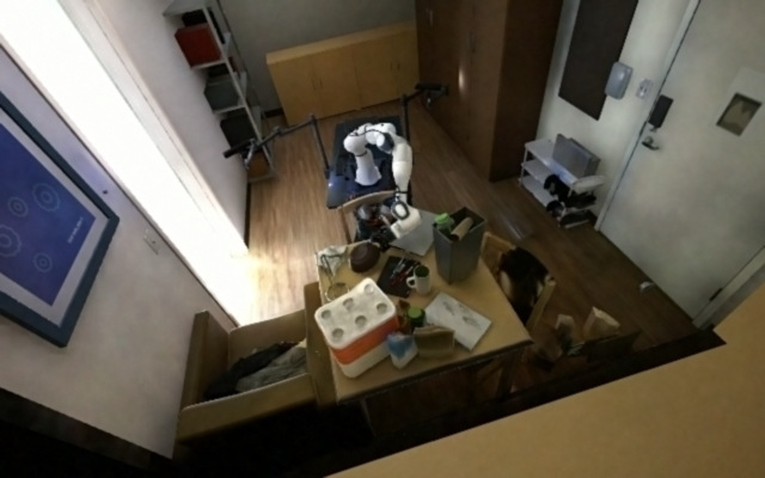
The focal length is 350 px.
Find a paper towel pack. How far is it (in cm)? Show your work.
Position in the image: (362, 334)
Edges: (328, 348), (394, 306)
Apparent size = √((394 - 328)² + (348 - 306)²) = 78 px
True size ≈ 30.7 cm
Distance from the camera = focal length × true size / apparent size = 350 × 30.7 / 78 = 137.8 cm
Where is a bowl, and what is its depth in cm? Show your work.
Position in the image: (363, 261)
Edges: (351, 269), (375, 245)
Apparent size = √((375 - 351)² + (269 - 245)²) = 34 px
True size ≈ 19.4 cm
Distance from the camera = focal length × true size / apparent size = 350 × 19.4 / 34 = 199.7 cm
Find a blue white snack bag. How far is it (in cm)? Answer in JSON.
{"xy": [402, 343], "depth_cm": 137.8}
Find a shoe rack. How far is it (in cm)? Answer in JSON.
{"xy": [542, 157], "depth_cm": 301.1}
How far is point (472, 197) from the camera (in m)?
3.439
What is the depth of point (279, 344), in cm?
196.8
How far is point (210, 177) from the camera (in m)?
2.876
